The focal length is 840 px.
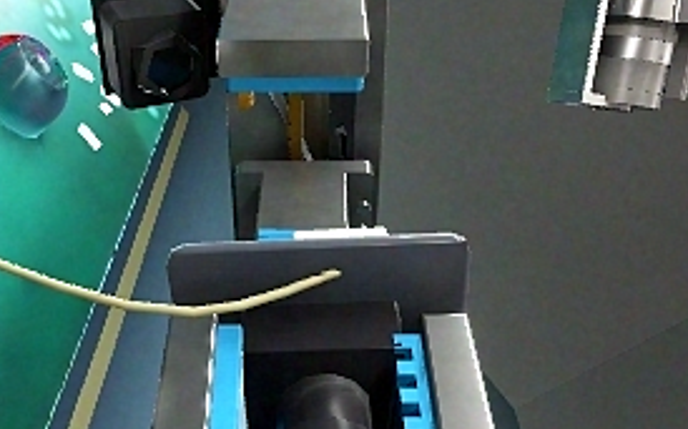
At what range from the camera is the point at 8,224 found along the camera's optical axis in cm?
48.9

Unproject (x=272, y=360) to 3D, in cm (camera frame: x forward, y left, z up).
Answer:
(10.1, 0.9, -1.8)

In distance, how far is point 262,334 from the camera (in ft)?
0.34

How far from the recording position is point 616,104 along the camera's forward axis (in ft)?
1.81

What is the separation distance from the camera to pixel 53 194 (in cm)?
55.2

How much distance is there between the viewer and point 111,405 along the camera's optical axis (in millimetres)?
1803

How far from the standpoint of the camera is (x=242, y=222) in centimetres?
23.7

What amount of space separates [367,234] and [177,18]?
12.4cm

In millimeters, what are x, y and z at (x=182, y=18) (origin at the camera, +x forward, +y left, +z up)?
(211, 41, 49)

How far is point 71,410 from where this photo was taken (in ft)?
5.50

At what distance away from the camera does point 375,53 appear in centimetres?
22.7

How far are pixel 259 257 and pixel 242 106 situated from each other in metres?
0.13

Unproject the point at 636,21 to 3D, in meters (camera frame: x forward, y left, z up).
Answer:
(0.536, -0.177, 0.117)

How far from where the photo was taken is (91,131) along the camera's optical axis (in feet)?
2.14
